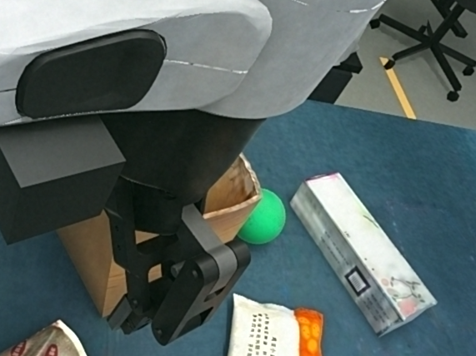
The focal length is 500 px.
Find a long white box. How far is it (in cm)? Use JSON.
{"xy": [342, 220], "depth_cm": 57.9}
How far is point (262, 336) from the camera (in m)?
0.473
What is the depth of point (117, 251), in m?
0.213
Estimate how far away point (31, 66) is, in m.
0.093
